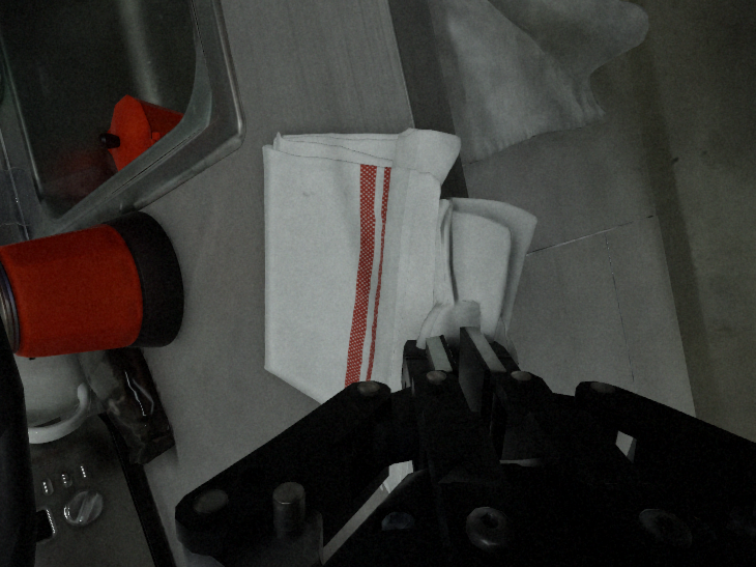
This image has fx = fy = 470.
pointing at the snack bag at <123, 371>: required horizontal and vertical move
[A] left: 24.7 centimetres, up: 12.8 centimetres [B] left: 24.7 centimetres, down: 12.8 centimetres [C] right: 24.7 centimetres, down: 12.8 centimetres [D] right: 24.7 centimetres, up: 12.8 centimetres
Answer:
[B]
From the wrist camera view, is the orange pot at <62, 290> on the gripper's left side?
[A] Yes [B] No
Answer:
[A]
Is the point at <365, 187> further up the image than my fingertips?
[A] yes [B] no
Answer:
[A]
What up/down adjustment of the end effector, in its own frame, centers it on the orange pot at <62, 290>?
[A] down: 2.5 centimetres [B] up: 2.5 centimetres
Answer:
[A]
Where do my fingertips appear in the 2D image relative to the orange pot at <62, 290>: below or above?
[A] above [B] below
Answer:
[B]
